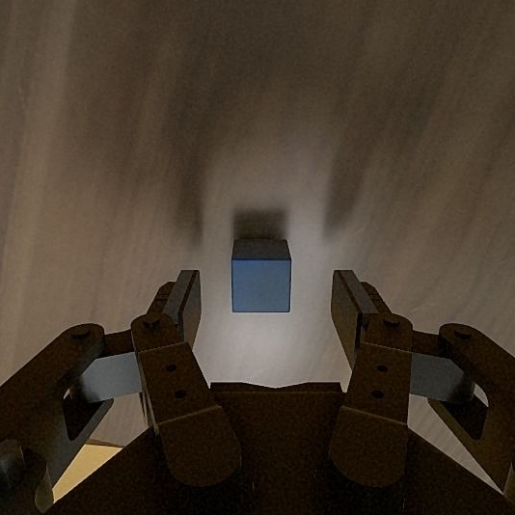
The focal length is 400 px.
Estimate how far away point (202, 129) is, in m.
0.172
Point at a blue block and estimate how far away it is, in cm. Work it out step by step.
Location: (252, 294)
Edge pixels: (261, 239), (261, 312)
Size in pixels = 312 - 239 = 73 px
Real size ≈ 3.4 cm
Distance from the camera = focal length · real size / size in pixels = 400 · 3.4 / 73 = 18.6 cm
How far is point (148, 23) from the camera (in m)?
0.158
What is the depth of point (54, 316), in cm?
20.2
